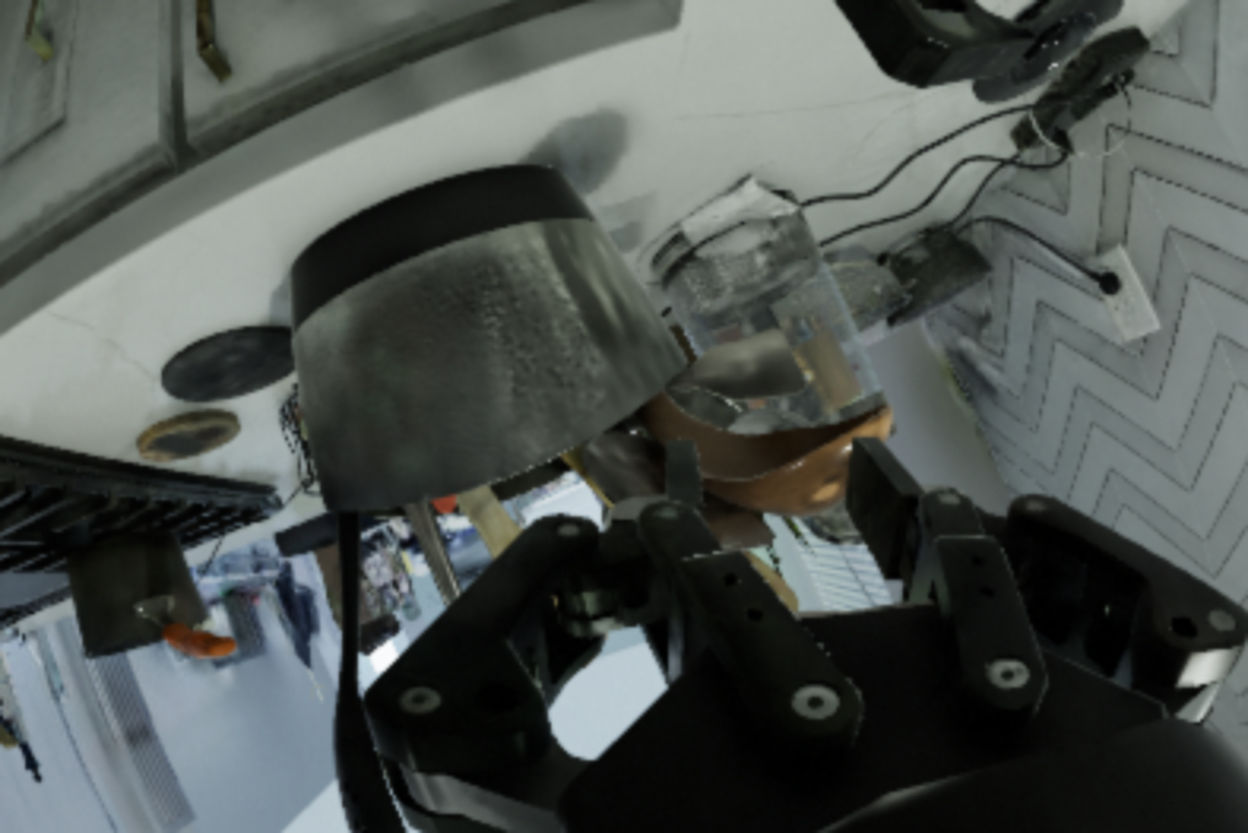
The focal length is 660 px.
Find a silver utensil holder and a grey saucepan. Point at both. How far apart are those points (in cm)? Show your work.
Silver utensil holder: pixel (511, 280), depth ≈ 31.0 cm
Grey saucepan: pixel (115, 581), depth ≈ 49.8 cm
Offset in the image plane ≈ 54.0 cm
Depth offset = 49.8 - 31.0 = 18.8 cm
Straight-line distance = √(offset in the image plane² + depth offset²) = √(54.0² + 18.8²) = 57.2 cm
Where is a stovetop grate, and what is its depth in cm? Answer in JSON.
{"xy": [11, 489], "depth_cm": 31.8}
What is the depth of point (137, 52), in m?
0.297
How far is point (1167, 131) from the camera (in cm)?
56.4
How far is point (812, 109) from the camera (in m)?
0.435
